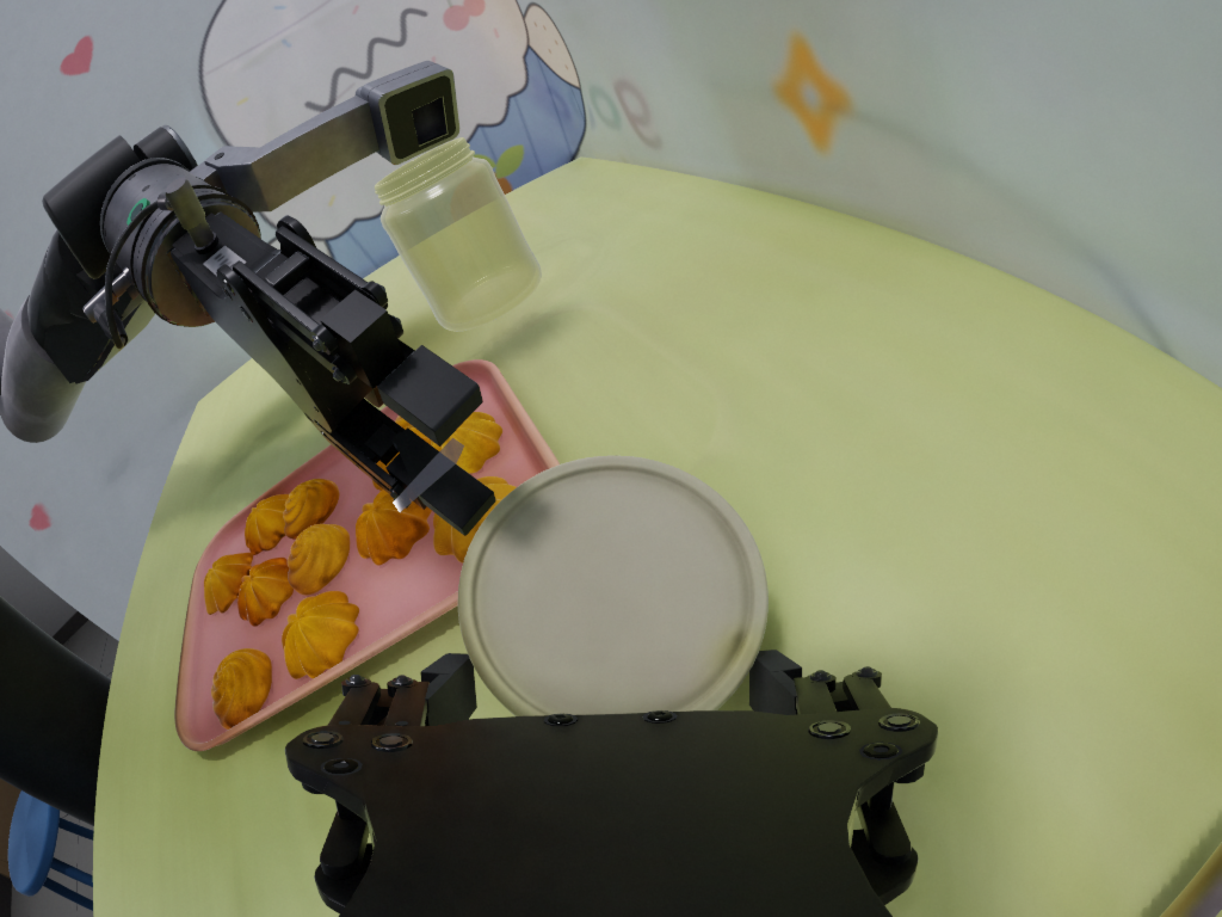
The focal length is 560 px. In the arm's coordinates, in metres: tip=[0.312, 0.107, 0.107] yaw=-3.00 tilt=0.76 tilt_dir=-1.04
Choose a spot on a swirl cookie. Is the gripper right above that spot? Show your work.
Swirl cookie: at (236, 677)
Going straight down, the gripper lands at: (645, 720)
Error right in the image ≈ -0.183 m
Error up in the image ≈ 0.019 m
Image right, in the arm's axes = (cos(yaw), sin(yaw)) = (cos(-3.00), sin(-3.00)) = (-0.990, -0.141)
Image up, in the arm's axes = (-sin(yaw), cos(yaw)) = (0.141, -0.990)
Move = error right * image right + error up * image up = -0.183 * (-0.990, -0.141) + 0.019 * (0.141, -0.990) = (0.184, 0.007) m
Target = tip + move = (0.312, 0.107) + (0.184, 0.007) = (0.496, 0.114) m
Length of the move = sqrt(0.184^2 + 0.007^2) = 0.184 m
Lined up (within 0.02 m)? 0.184 >= 0.02, so no
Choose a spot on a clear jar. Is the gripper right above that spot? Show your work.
Clear jar: at (442, 202)
Going straight down, the gripper lands at: (645, 720)
Error right in the image ≈ -0.087 m
Error up in the image ≈ 0.279 m
Image right, in the arm's axes = (cos(yaw), sin(yaw)) = (cos(-3.00), sin(-3.00)) = (-0.990, -0.141)
Image up, in the arm's axes = (-sin(yaw), cos(yaw)) = (0.141, -0.990)
Move = error right * image right + error up * image up = -0.087 * (-0.990, -0.141) + 0.279 * (0.141, -0.990) = (0.125, -0.264) m
Target = tip + move = (0.312, 0.107) + (0.125, -0.264) = (0.437, -0.157) m
Length of the move = sqrt(0.125^2 + (-0.264)^2) = 0.292 m
Lined up (within 0.02 m)? 0.292 >= 0.02, so no
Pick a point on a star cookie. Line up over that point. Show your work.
Star cookie: at (260, 599)
Going straight down, the gripper lands at: (645, 720)
Error right in the image ≈ -0.193 m
Error up in the image ≈ 0.065 m
Image right, in the arm's axes = (cos(yaw), sin(yaw)) = (cos(-3.00), sin(-3.00)) = (-0.990, -0.141)
Image up, in the arm's axes = (-sin(yaw), cos(yaw)) = (0.141, -0.990)
Move = error right * image right + error up * image up = -0.193 * (-0.990, -0.141) + 0.065 * (0.141, -0.990) = (0.200, -0.037) m
Target = tip + move = (0.312, 0.107) + (0.200, -0.037) = (0.512, 0.070) m
Length of the move = sqrt(0.200^2 + (-0.037)^2) = 0.203 m
Lined up before moving (within 0.02 m)? 0.203 >= 0.02, so no
